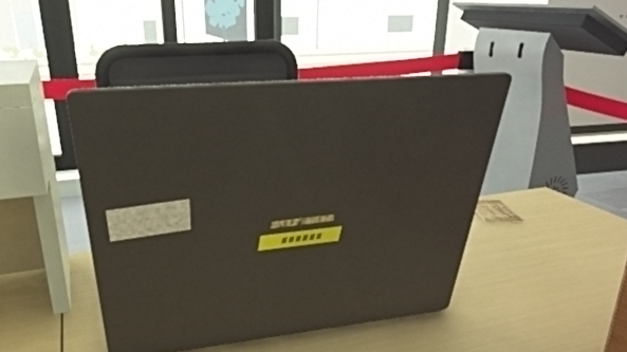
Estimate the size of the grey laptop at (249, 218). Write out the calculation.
Actual span ≈ 32.4 cm
Edge pixels: (86, 225), (475, 209)
Span in pixels = √((475 - 86)² + (225 - 209)²) = 389 px
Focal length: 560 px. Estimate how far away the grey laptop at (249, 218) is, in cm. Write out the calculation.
Depth = focal length × actual span / span in pixels = 560 × 32.4 / 389 = 46.6 cm
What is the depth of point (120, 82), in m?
1.20
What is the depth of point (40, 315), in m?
0.56
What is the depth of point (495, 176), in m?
1.58
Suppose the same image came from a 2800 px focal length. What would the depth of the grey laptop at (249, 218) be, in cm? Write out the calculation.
Depth = focal length × actual span / span in pixels = 2800 × 32.4 / 389 = 233.2 cm
